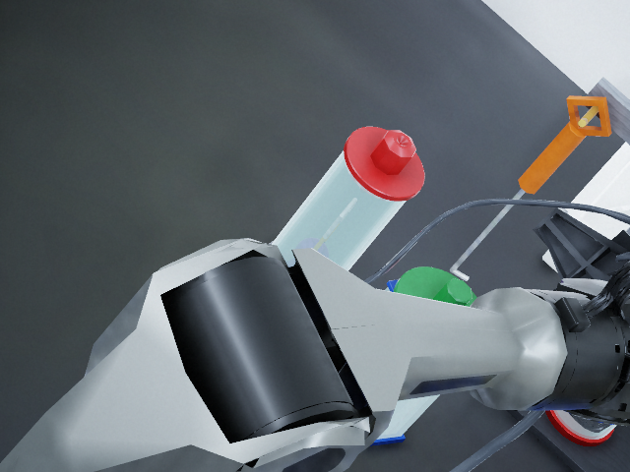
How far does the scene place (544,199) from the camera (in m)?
1.65

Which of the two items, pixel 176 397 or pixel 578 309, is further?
pixel 578 309

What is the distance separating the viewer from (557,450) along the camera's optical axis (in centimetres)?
147.8

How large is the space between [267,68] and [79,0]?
15.3cm

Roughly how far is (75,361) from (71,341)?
0.01 meters

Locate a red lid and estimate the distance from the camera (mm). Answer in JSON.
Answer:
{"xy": [388, 171], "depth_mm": 1349}

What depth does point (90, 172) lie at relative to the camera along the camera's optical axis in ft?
4.71

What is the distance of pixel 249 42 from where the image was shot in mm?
1592

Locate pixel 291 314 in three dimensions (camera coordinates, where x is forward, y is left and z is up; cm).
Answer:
(83.9, 0.9, -3.1)

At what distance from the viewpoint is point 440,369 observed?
34.98 inches

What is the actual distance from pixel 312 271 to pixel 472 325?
96mm

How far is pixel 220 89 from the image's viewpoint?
5.071 ft

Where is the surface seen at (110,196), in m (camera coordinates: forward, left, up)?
(1.431, 0.140, 0.027)

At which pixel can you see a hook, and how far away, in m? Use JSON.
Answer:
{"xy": [535, 171], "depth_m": 1.345}

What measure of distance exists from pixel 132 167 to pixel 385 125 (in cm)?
24.0

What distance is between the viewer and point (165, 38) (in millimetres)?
1550

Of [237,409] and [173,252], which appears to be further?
[173,252]

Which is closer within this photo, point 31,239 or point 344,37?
point 31,239

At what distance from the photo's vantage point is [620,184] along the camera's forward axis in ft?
5.56
